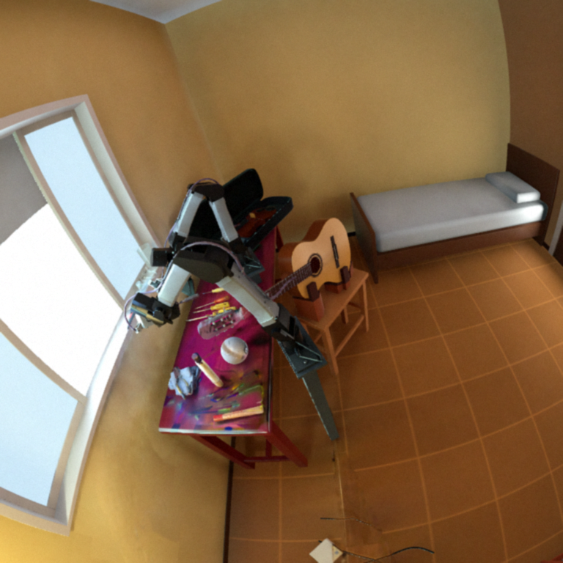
**Question:** Determine the distance from pixel (180, 240) to the white sphere at (230, 353).
**Answer:** Roughly 0.5 meters in a straight line.

**Question:** Which is the more distant of pixel (284, 449) and pixel (428, 232)?
**Answer:** Probably pixel (428, 232).

**Question:** Please report the distance between the lens and the white sphere at (230, 353).
**Answer:** Roughly 1.0 meters from the viewpoint.

**Question:** Which is closer: pixel (341, 250), pixel (294, 180)?
**Answer:** The closer one is pixel (341, 250).

**Question:** Estimate how far from the lens pixel (180, 240) is.
**Answer:** Looks like 1.0 meters.

**Question:** Estimate the distance between the camera and pixel (273, 149).
**Answer:** Somewhere near 2.4 meters.

**Question:** Need depth of pixel (361, 226) from the camera.
**Answer:** Roughly 2.4 meters from the viewpoint.

